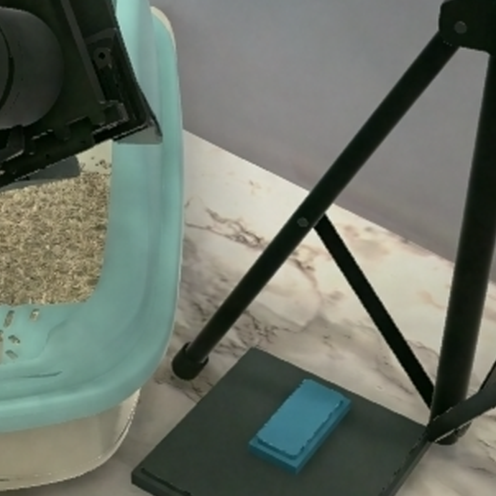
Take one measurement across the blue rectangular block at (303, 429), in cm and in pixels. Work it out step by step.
Physical size ≈ 3.2 cm
Endpoints: (279, 409), (321, 443)
Size in the image = √((321 - 279)² + (443 - 409)²) = 54 px
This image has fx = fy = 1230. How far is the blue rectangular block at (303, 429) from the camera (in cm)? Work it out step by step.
Depth = focal length · physical size / size in the image = 1230 · 3.2 / 54 = 72.9 cm
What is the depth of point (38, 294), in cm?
81.4
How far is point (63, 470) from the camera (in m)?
0.673
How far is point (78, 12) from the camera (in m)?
0.607
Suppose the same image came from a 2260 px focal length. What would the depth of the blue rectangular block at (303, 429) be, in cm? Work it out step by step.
Depth = focal length · physical size / size in the image = 2260 · 3.2 / 54 = 133.9 cm
